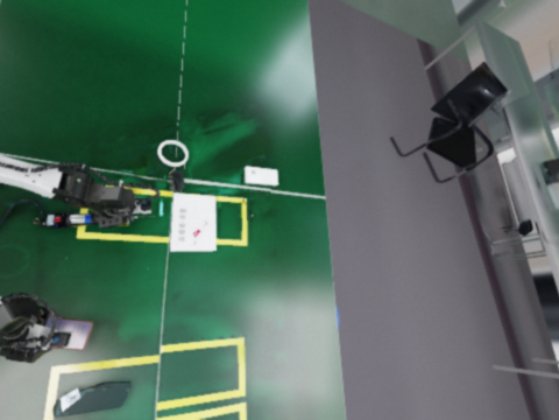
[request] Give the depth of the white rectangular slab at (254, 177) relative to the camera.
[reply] 1.204 m
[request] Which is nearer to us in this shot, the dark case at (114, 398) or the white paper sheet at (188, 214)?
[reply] the dark case
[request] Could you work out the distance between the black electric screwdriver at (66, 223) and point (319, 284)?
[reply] 0.890 m
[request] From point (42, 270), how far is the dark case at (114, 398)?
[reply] 0.409 m
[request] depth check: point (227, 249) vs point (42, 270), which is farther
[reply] point (227, 249)
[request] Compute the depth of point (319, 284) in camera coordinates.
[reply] 1.215 m
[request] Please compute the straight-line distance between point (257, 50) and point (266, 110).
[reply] 0.332 m
